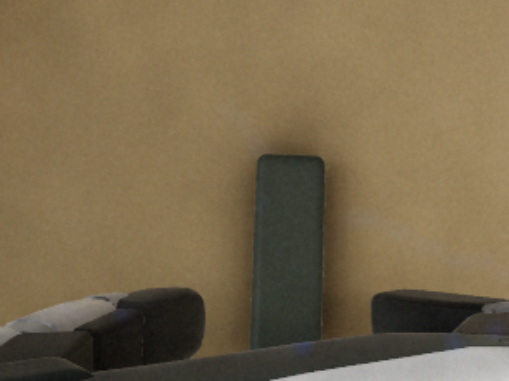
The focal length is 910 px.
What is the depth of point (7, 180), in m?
0.27
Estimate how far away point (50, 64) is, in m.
0.28
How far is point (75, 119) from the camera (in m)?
0.27
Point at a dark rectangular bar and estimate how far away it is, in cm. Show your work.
Location: (289, 224)
Opposite edges: (254, 251), (324, 253)
Apparent size = sqrt((324 - 254)**2 + (253 - 251)**2) = 70 px
True size ~ 2.0 cm
Distance from the camera = focal length * true size / apparent size = 910 * 2.0 / 70 = 26.0 cm
